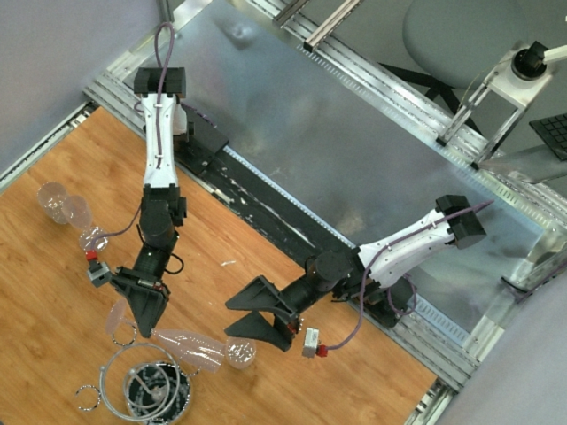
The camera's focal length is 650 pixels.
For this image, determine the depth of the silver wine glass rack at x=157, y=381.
approx. 1.45 meters
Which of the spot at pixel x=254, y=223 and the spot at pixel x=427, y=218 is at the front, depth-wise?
the spot at pixel x=427, y=218
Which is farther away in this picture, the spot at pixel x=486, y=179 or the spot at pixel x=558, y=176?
the spot at pixel x=486, y=179
